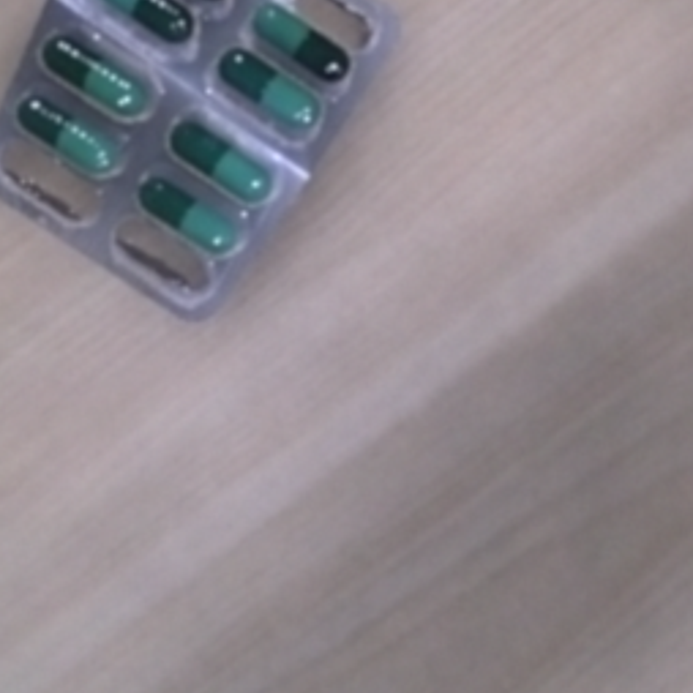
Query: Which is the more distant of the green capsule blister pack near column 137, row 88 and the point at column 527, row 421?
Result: That's the point at column 527, row 421.
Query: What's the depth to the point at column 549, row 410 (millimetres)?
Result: Maybe 166 mm.
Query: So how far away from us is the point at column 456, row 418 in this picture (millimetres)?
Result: That's 163 mm.
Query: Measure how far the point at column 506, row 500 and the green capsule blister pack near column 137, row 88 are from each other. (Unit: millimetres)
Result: I get 112 mm.
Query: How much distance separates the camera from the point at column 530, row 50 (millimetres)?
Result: 154 mm from the camera.
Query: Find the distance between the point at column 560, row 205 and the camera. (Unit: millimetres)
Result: The point at column 560, row 205 sits about 160 mm away.
